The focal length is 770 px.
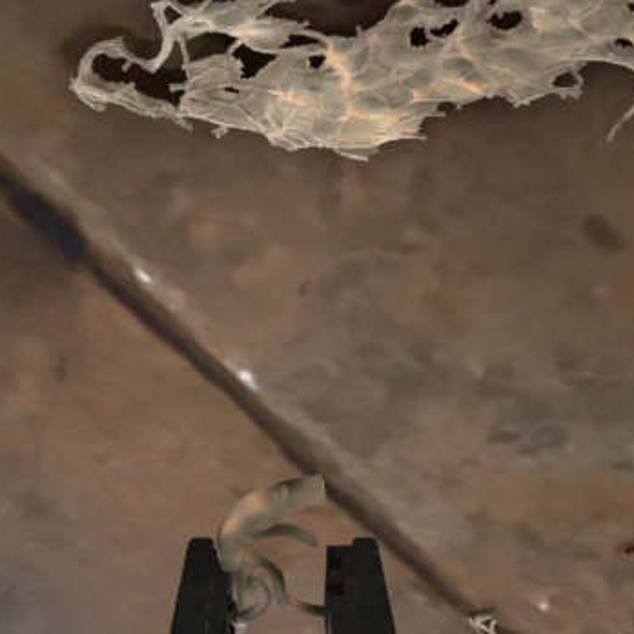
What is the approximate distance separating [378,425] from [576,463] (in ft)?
0.19

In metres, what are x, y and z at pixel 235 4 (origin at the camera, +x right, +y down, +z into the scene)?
(-0.015, -0.058, 0.137)

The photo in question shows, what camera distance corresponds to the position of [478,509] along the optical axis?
227 millimetres

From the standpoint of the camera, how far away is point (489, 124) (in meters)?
0.16

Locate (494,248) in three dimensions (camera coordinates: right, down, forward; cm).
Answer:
(4.1, -1.6, 17.7)

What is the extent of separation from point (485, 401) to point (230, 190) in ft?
0.29

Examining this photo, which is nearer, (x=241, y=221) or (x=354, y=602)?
(x=354, y=602)

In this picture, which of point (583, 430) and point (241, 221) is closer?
point (241, 221)

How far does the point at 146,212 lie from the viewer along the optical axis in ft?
0.55

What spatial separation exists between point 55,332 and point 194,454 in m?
0.05

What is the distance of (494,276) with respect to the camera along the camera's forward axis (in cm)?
18.2

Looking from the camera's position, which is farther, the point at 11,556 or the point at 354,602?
the point at 11,556

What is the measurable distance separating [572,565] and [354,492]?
74 mm

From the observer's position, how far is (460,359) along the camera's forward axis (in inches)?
7.70

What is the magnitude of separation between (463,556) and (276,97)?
0.515ft

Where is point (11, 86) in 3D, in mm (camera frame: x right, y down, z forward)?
(-62, -47, 149)

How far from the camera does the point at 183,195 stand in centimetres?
16.5

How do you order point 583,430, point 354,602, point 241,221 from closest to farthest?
1. point 354,602
2. point 241,221
3. point 583,430

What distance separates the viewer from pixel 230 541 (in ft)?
0.35

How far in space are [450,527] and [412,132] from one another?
124 mm

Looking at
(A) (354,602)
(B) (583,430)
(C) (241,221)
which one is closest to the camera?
(A) (354,602)

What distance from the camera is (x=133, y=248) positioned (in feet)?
0.56

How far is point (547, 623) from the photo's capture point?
0.26m
